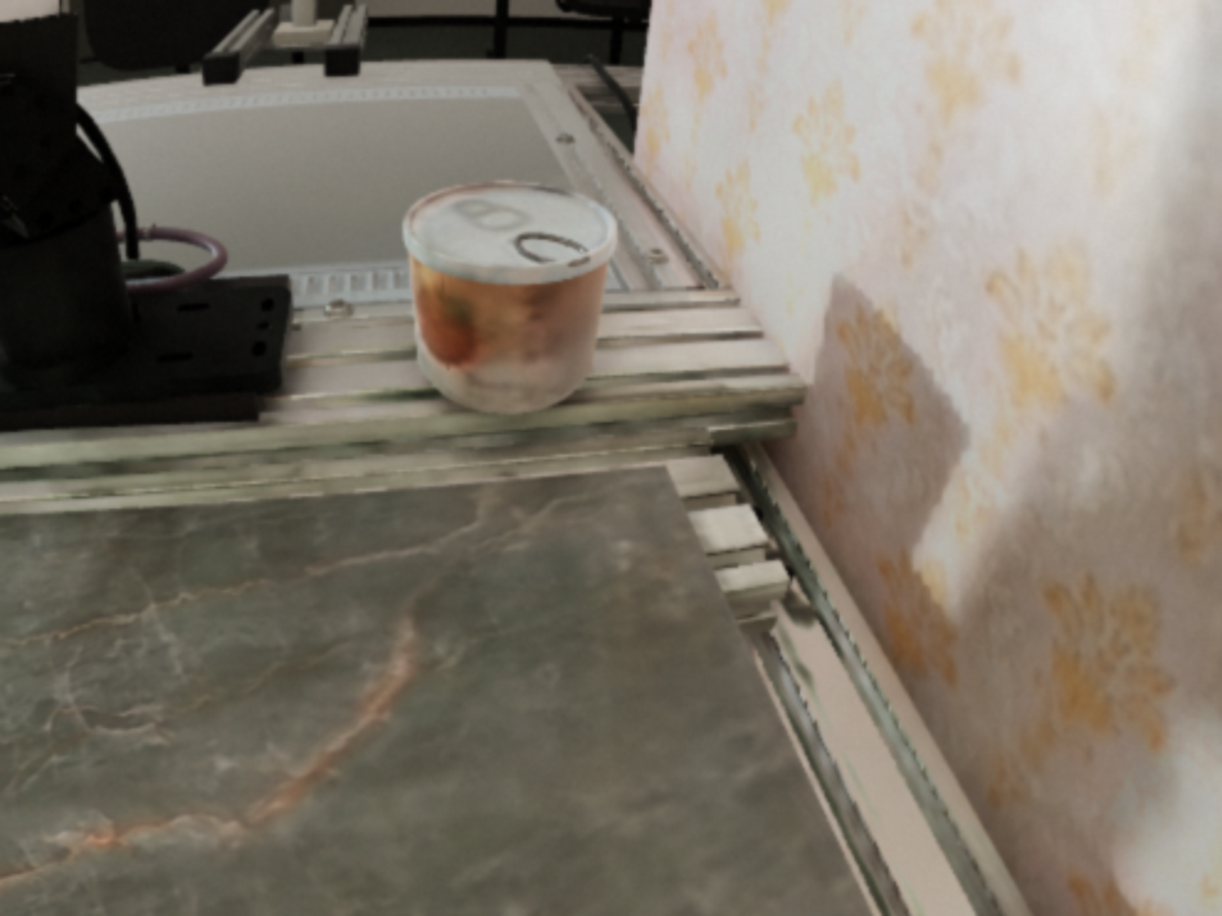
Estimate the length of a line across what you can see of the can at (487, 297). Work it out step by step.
True size ≈ 7.0 cm
Endpoints: (412, 297), (601, 297)
Size in pixels = 601 - 412 = 189 px
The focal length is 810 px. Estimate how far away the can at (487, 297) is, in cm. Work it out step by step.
Distance = focal length · true size / size in pixels = 810 · 7.0 / 189 = 30.0 cm
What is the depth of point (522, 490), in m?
0.271
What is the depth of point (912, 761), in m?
0.261
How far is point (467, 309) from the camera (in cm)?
27.3
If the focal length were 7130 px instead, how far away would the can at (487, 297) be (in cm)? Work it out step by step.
Distance = focal length · true size / size in pixels = 7130 · 7.0 / 189 = 264.1 cm
